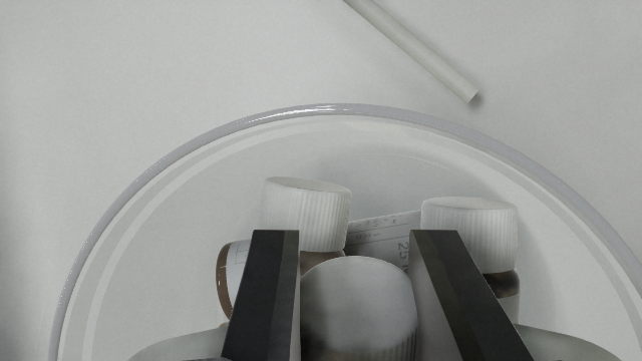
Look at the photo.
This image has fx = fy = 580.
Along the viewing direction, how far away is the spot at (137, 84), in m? roughly 0.181 metres
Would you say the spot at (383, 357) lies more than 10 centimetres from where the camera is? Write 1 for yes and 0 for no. 0
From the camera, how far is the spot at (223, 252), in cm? roughly 16.1 centimetres
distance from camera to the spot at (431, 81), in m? roughly 0.166 metres
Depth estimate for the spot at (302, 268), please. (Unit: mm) roughly 128 millimetres
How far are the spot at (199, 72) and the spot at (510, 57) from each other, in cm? roughly 9.1 centimetres
